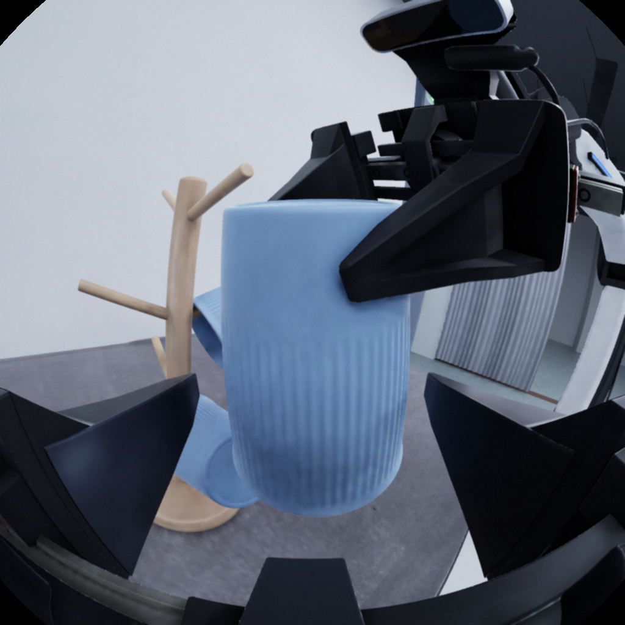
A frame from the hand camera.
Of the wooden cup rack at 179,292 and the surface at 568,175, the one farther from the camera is the wooden cup rack at 179,292.
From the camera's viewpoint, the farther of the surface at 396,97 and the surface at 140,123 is the surface at 396,97.
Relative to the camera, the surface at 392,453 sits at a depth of 9.7 centimetres.
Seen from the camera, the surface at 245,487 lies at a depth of 15.7 centimetres.
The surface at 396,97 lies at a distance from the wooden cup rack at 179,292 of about 160.4 centimetres.
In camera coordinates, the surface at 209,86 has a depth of 54.7 centimetres.
